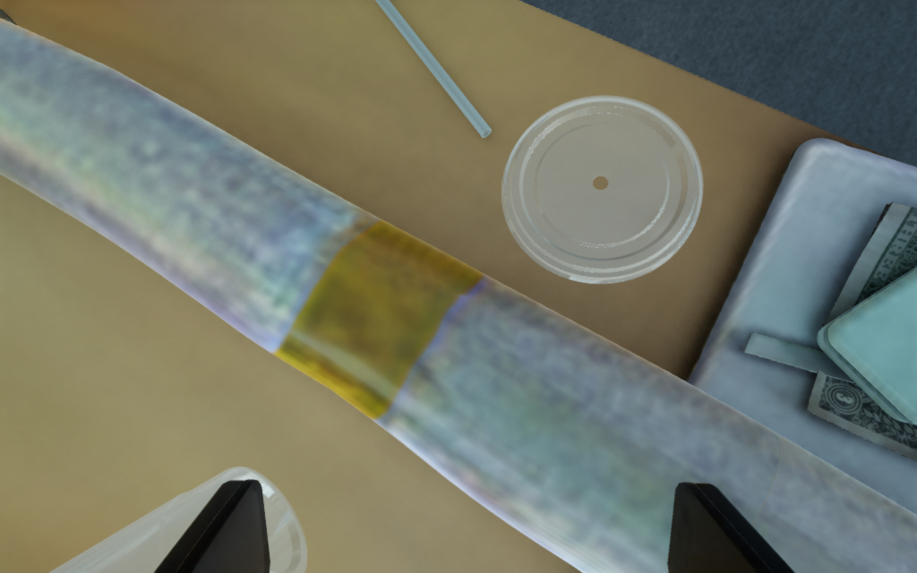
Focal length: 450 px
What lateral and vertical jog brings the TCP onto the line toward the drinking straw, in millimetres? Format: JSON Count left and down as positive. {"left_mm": 42, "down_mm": -168}
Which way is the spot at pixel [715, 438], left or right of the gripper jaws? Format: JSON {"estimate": "right"}
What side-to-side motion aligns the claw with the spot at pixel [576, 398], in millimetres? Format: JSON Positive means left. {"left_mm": -34}
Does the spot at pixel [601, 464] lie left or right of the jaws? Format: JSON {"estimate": "right"}
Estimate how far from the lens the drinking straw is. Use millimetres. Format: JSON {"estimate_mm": 252}
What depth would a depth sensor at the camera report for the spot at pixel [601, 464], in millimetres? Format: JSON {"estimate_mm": 132}
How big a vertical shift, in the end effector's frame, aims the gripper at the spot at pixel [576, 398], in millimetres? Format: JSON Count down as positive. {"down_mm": -3}
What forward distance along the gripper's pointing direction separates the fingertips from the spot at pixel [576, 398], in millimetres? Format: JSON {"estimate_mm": 41}
